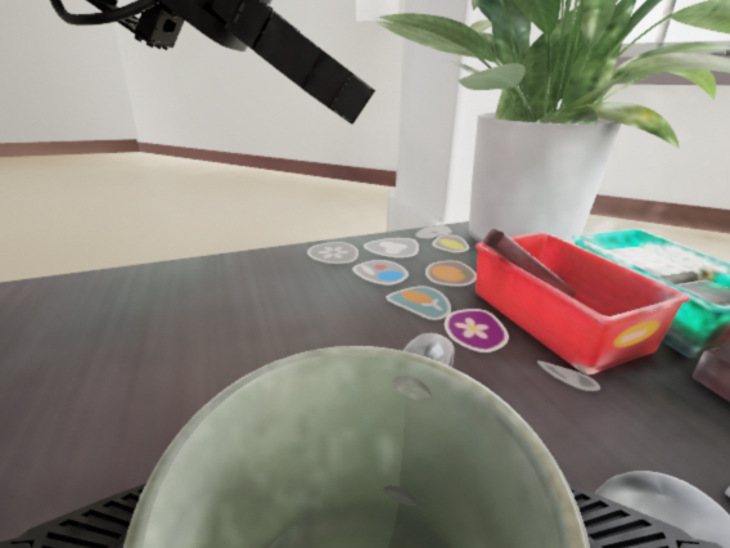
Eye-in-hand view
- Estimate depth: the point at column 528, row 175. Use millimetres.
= 436
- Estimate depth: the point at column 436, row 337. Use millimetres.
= 153
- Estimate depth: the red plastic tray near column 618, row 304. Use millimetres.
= 348
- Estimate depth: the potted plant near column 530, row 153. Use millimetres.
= 425
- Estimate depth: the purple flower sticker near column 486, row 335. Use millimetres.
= 341
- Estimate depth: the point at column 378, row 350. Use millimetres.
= 129
